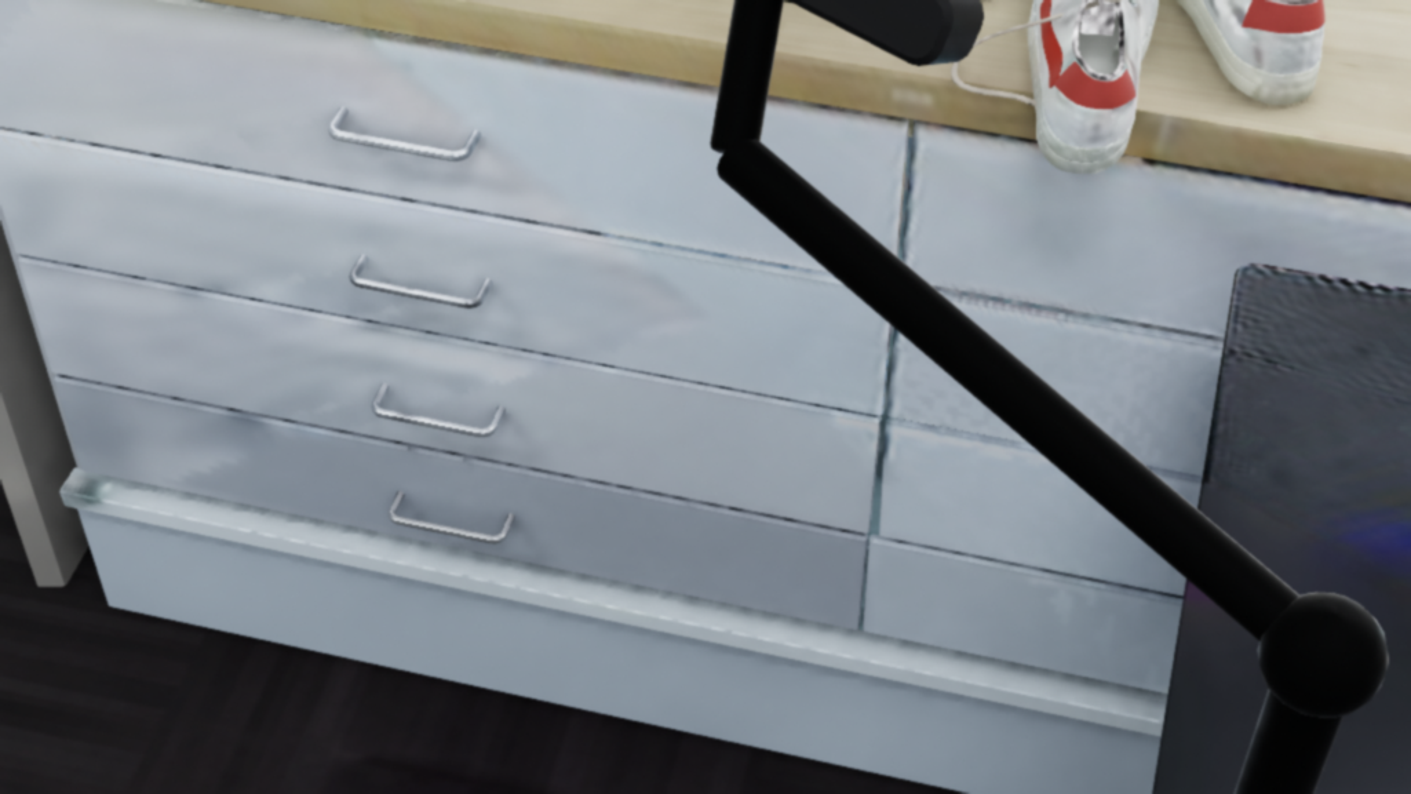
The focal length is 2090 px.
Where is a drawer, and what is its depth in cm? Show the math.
Pixel: (365, 368)
Endpoints: (34, 316), (876, 474)
Size in pixels = √((876 − 34)² + (474 − 316)²) = 857 px
True size ≈ 76.6 cm
Depth = focal length × true size ÷ size in pixels = 2090 × 76.6 ÷ 857 = 186.8 cm
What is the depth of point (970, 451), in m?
1.689
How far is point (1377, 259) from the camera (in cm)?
145.3
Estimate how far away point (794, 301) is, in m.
1.622
